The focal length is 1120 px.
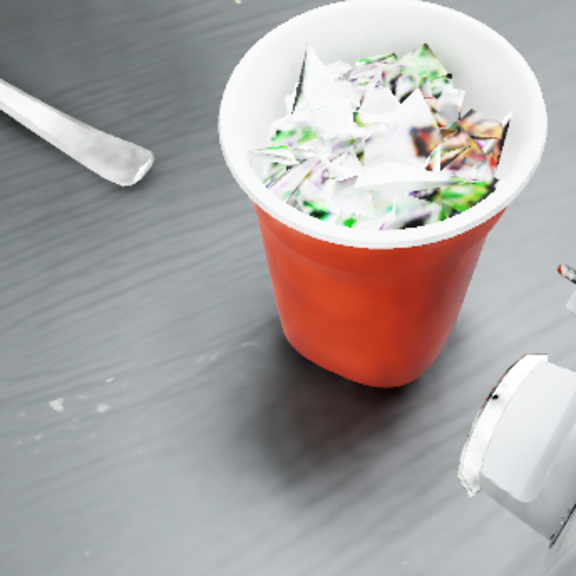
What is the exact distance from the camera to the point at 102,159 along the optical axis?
388mm

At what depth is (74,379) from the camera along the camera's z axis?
0.345 m

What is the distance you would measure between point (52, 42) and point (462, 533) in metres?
0.241

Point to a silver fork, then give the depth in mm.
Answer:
(133,164), 385 mm

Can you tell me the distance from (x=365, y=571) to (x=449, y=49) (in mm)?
142

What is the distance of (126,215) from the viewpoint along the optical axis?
37.9 centimetres

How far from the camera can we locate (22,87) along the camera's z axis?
414 millimetres

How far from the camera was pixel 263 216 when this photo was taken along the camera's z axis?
0.903 feet

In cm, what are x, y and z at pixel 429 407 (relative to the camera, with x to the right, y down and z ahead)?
(4.2, 3.5, 33.4)

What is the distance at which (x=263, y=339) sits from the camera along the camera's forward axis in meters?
0.349

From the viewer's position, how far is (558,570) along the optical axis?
19.7cm

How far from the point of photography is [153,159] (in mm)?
386

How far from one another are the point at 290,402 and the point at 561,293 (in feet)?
0.302

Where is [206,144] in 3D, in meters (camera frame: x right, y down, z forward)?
(-0.029, -0.051, 0.393)
